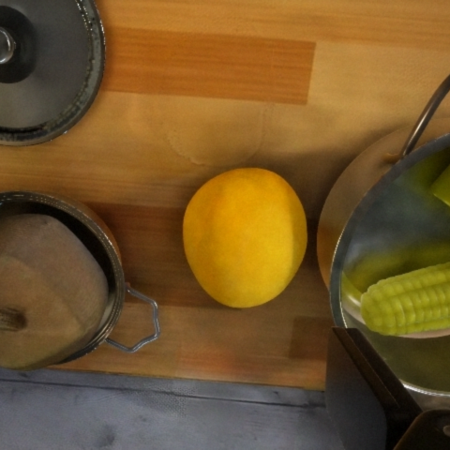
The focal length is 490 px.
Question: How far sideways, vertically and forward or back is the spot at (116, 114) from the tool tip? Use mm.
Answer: left: 30 mm, then up: 58 mm, then forward: 136 mm

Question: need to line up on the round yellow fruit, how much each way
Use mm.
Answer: right: 28 mm, then up: 13 mm

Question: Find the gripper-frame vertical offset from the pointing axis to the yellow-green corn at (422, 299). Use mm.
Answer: down: 33 mm

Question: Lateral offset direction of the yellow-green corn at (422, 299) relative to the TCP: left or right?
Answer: right

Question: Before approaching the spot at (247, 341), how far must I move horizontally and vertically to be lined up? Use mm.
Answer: right: 43 mm, then down: 77 mm

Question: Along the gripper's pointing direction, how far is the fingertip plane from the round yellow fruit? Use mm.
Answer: 81 mm

